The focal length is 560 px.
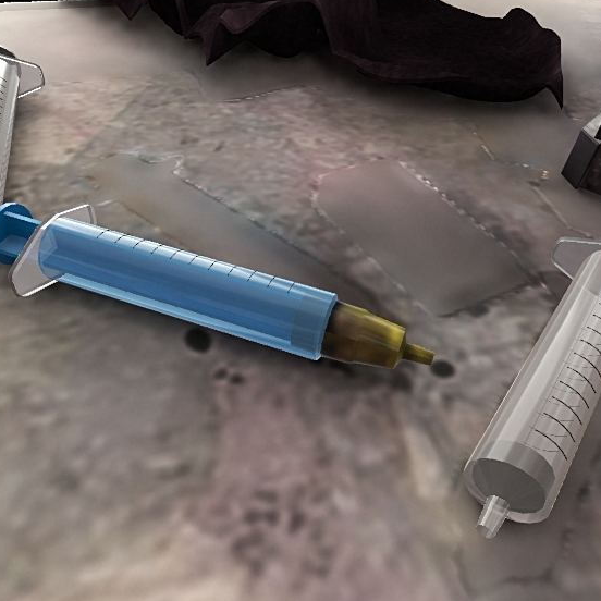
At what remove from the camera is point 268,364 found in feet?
0.394

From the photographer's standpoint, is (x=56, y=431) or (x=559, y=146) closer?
(x=56, y=431)

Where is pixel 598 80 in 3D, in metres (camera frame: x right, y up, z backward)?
(0.128, 0.094, -0.249)

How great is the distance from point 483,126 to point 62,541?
191 mm

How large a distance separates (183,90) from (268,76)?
36mm

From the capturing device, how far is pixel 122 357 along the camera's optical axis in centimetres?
11.8

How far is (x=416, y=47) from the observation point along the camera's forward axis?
0.255m

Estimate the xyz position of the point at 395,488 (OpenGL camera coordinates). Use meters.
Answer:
(0.018, -0.035, -0.101)

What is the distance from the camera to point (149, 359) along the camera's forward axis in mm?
118

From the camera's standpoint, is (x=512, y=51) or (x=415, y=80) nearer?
(x=415, y=80)

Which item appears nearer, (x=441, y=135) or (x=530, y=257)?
(x=530, y=257)

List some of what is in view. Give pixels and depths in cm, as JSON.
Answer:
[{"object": "blue syringe", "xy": [285, 308], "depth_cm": 11.3}, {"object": "dark purple cloth", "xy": [519, 59], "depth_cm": 24.9}]

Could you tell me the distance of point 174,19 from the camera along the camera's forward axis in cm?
23.9

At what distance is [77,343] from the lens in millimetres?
120

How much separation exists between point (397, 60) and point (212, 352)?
17.3cm

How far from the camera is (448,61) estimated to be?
244 mm

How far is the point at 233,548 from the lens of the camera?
0.091 metres

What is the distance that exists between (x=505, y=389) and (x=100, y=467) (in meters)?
0.084
